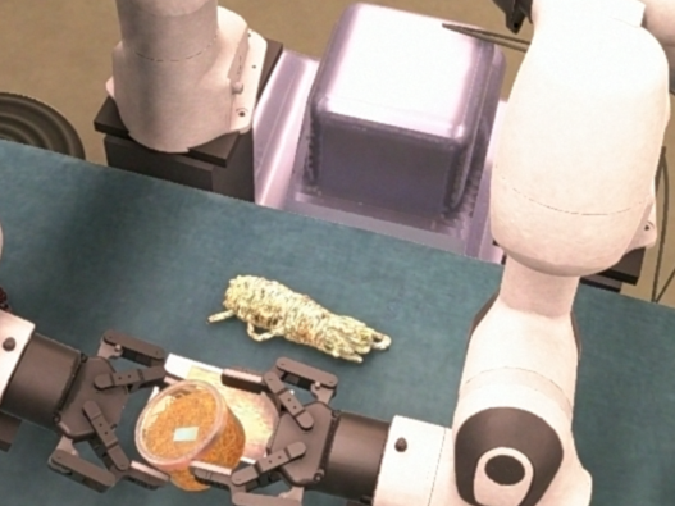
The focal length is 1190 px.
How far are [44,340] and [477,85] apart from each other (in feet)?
2.207

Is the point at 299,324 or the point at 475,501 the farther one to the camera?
the point at 299,324

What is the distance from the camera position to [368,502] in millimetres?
1041

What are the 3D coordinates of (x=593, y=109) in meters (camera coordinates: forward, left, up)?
(0.742, -0.160, 0.090)

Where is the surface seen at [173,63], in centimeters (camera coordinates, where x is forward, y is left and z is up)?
(132.3, 18.2, 21.0)

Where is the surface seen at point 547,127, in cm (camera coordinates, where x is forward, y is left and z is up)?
(76.0, -13.4, 8.0)

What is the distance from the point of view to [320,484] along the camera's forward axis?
1.032 metres

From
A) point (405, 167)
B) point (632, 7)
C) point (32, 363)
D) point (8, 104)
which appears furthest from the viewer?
point (8, 104)

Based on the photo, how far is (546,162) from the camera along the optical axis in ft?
2.527

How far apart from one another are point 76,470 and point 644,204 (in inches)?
21.32

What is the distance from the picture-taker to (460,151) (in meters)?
1.462

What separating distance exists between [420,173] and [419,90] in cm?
10.6

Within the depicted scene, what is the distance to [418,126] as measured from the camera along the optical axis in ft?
4.758

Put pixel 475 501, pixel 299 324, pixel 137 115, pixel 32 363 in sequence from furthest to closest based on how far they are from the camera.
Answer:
pixel 137 115 → pixel 299 324 → pixel 32 363 → pixel 475 501

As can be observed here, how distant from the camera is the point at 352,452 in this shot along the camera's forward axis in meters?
1.021

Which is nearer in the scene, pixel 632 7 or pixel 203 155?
pixel 632 7

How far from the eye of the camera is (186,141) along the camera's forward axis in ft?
4.652

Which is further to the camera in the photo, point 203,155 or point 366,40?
point 366,40

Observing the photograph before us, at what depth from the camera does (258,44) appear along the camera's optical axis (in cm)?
152.0

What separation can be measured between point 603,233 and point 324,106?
2.345 ft

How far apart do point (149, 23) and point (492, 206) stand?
577mm

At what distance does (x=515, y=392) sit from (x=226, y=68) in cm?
60.9

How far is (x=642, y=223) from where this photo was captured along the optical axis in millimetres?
1336
